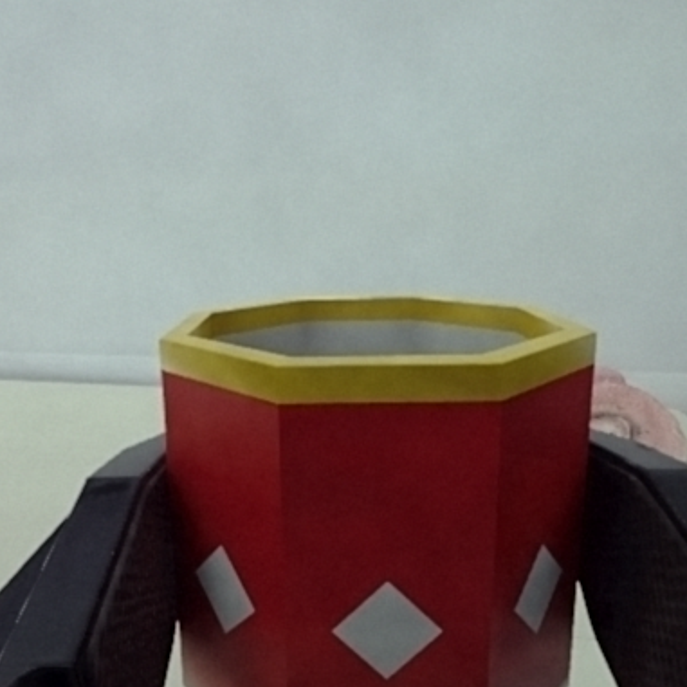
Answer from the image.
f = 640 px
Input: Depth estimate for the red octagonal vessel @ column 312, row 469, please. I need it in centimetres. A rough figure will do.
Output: 7 cm.
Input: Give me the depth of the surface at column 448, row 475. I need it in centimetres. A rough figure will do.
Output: 7 cm.
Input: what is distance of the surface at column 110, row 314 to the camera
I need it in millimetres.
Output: 752 mm.
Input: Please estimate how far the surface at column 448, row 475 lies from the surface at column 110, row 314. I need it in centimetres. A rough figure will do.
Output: 75 cm.
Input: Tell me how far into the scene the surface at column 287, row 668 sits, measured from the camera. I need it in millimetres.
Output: 70 mm.
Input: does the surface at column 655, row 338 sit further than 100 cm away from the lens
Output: No.
